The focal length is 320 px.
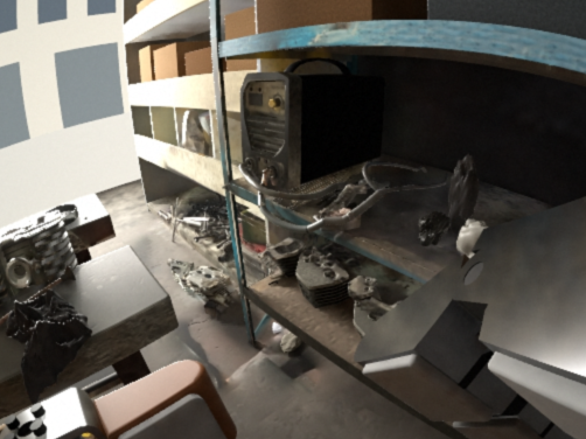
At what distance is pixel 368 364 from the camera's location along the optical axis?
0.219 ft

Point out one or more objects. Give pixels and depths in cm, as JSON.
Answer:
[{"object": "welding machine", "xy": [341, 130], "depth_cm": 72.0}, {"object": "dark cloth rag", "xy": [33, 323], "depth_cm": 24.7}]

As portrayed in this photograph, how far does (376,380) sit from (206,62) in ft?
3.925

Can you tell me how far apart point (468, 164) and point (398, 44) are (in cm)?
24.9

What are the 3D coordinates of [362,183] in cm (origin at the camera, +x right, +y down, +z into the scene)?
(13.3, -6.8, 59.8)

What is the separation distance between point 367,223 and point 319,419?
0.590 meters

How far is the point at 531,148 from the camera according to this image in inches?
24.88

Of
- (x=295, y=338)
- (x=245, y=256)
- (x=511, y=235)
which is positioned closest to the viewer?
(x=511, y=235)

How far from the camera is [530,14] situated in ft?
0.806

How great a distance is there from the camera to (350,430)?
72.4 cm

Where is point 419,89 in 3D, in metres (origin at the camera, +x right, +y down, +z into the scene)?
(0.363, -0.374, 0.812)

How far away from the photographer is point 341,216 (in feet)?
1.651

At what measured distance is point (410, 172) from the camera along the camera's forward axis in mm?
812

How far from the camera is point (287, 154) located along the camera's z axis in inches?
24.46

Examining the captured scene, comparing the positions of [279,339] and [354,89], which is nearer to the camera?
[354,89]

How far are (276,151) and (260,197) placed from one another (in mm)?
111

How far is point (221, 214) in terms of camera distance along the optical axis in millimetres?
1657

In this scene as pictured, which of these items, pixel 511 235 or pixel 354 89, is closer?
pixel 511 235
